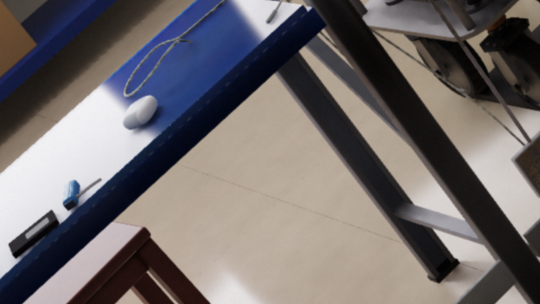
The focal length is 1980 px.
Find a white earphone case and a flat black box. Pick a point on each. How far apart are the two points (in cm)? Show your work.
White earphone case: at (137, 113), depth ≈ 298.1 cm
Flat black box: at (39, 228), depth ≈ 287.8 cm
Difference in the image plane ≈ 21.4 cm
Depth difference = 298.1 − 287.8 = 10.3 cm
Total distance = √(difference in the image plane² + depth difference²) = √(21.4² + 10.3²) = 23.7 cm
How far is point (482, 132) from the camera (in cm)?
397.4
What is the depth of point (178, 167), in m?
4.861
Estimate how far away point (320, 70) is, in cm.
480.5
